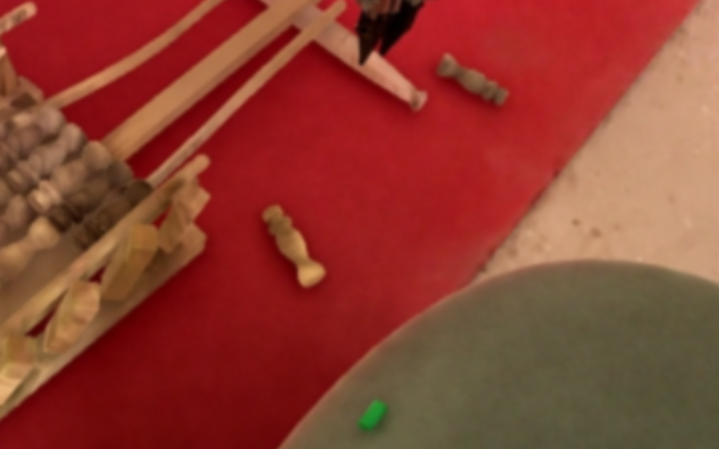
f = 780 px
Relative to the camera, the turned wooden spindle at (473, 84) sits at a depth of 0.797 m.
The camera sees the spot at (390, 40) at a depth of 0.667 m.
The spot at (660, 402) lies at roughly 0.396 m from the camera.
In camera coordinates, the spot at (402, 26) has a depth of 0.649 m.
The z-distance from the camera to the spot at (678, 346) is 0.417 m.
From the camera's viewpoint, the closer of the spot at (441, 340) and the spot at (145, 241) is the spot at (441, 340).
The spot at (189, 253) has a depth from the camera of 0.612 m.
